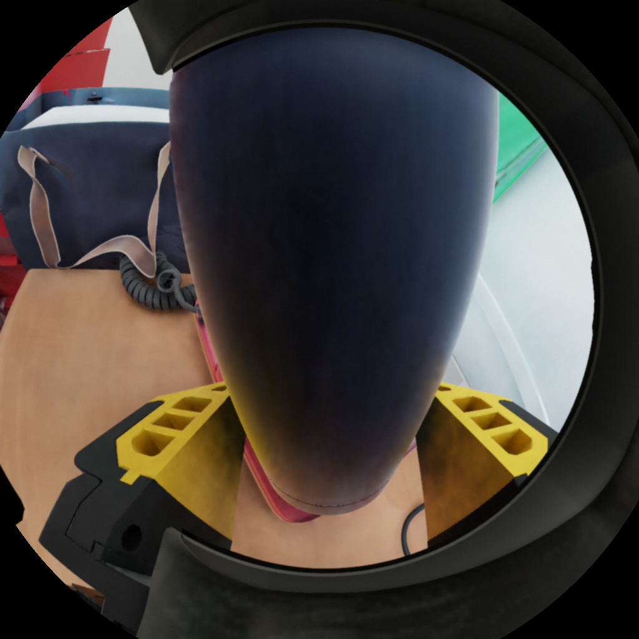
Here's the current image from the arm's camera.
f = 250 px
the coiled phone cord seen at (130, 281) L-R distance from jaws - Left 15cm
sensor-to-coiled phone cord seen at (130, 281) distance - 15cm
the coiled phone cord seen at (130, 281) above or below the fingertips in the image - Above
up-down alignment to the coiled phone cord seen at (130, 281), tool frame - Up 2cm
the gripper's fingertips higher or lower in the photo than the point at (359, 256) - Lower
